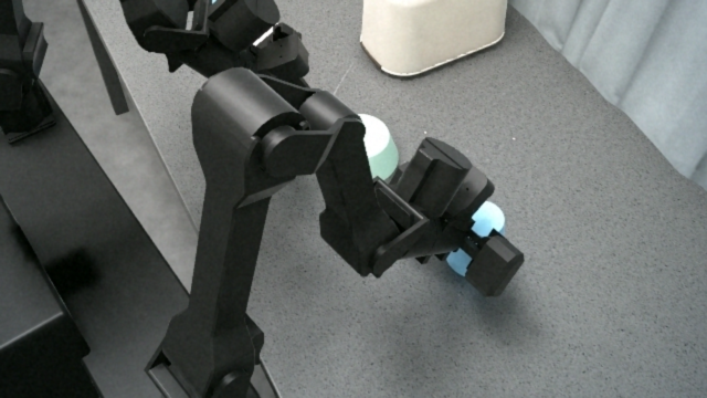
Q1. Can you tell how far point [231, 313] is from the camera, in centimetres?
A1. 66.4

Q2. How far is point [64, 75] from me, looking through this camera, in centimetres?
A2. 243.5

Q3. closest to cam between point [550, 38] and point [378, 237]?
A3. point [378, 237]

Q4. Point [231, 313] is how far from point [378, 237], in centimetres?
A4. 15.8

